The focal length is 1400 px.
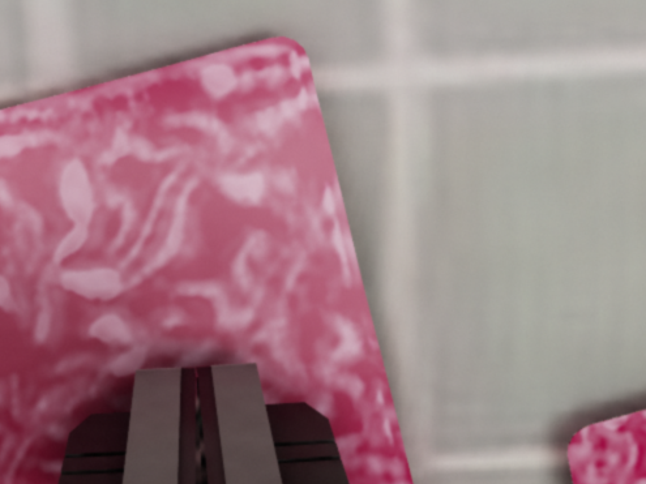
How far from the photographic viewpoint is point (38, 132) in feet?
0.50

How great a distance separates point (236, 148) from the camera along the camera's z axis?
6.05 inches

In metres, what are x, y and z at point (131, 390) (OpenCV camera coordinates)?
(-0.022, 0.017, 0.159)

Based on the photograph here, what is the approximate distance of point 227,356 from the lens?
0.16 meters

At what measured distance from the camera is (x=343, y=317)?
159 millimetres

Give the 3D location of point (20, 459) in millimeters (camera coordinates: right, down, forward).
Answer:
(-35, 25, 159)

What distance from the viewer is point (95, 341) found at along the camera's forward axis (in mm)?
157

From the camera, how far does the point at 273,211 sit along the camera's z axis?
0.16 metres

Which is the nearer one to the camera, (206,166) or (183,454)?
(183,454)

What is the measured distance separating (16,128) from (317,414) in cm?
4.5

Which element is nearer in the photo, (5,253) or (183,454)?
(183,454)

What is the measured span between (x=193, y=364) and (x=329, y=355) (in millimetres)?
15

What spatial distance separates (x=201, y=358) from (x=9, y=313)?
0.02m

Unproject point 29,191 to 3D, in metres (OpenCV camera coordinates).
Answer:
(-0.032, -0.006, 0.153)

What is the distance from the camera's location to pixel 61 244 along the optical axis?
0.15 meters

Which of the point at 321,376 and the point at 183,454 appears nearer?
the point at 183,454

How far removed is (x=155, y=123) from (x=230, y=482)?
0.04 m

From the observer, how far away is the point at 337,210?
0.16m

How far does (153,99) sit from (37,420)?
3.9 cm

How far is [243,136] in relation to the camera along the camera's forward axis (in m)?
0.15
